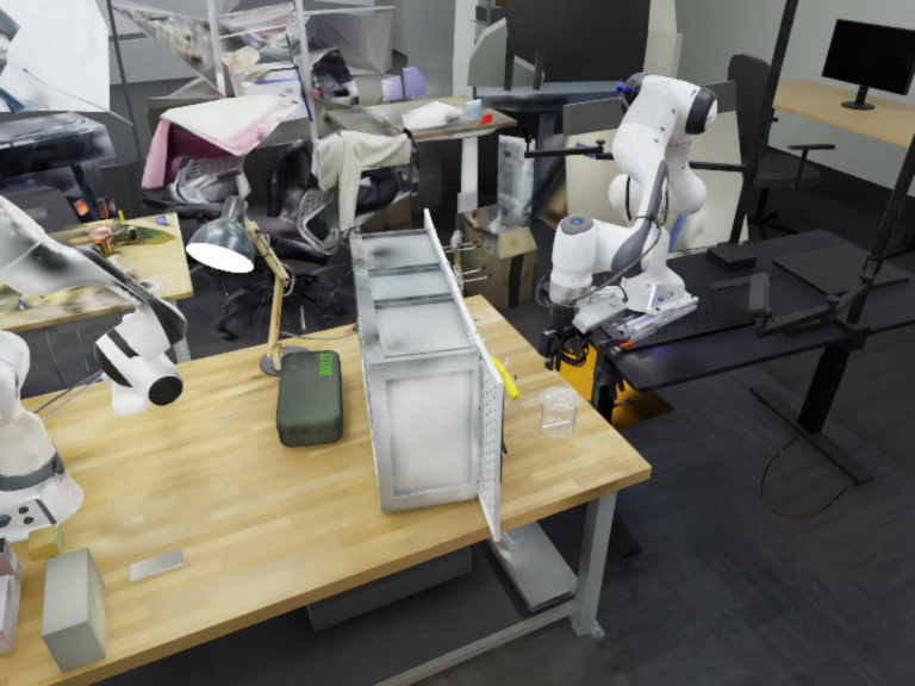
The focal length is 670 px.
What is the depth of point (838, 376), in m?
2.51
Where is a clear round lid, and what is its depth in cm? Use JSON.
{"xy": [552, 401], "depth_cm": 159.8}
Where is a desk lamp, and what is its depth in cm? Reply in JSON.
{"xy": [234, 229], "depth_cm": 154.7}
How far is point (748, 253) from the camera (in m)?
2.32
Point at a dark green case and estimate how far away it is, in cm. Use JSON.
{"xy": [299, 415], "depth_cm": 160.6}
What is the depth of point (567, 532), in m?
2.34
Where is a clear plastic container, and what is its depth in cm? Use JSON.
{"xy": [561, 422], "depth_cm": 160.4}
